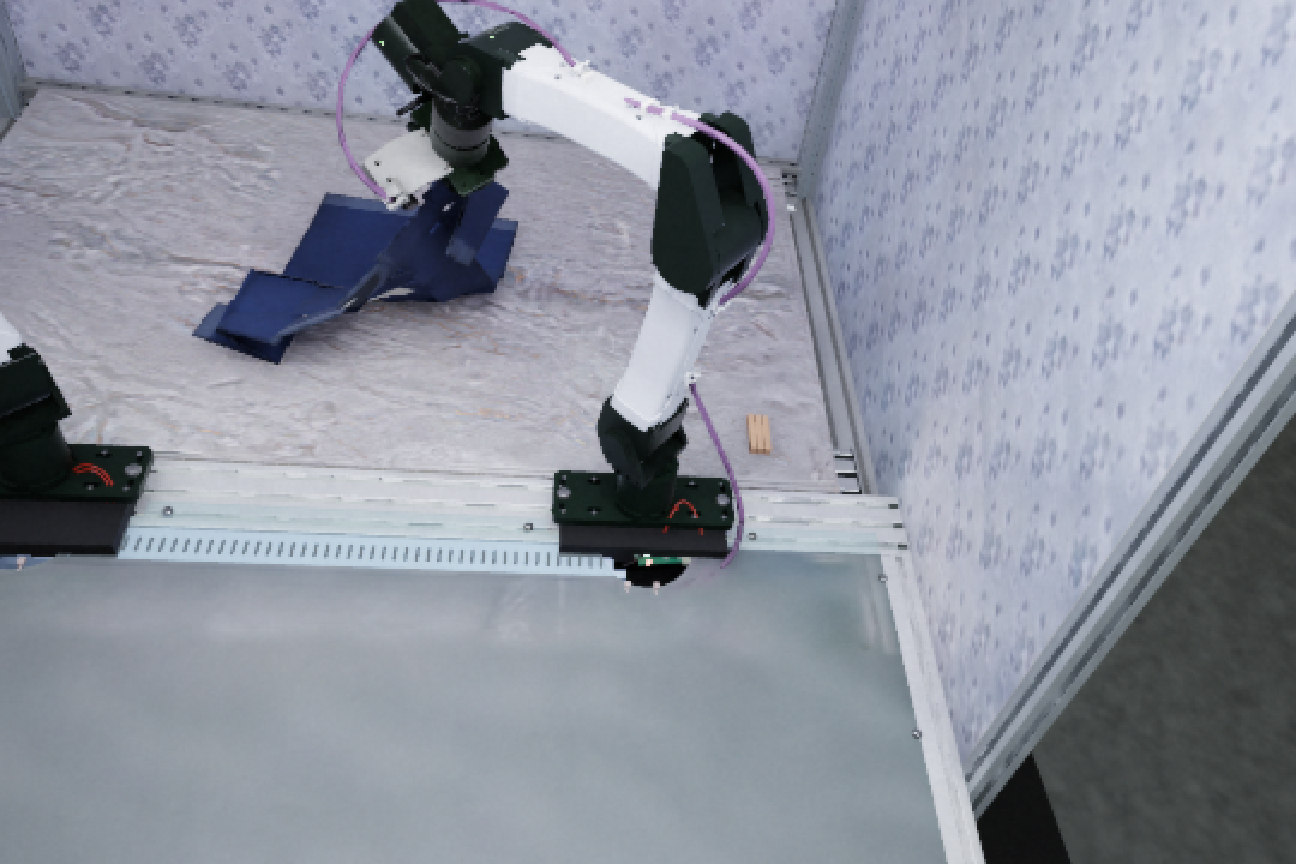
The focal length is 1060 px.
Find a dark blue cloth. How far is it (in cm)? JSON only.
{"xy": [349, 250], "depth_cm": 141.3}
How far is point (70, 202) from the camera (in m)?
1.39
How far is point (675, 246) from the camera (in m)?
0.88
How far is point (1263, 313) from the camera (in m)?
0.65
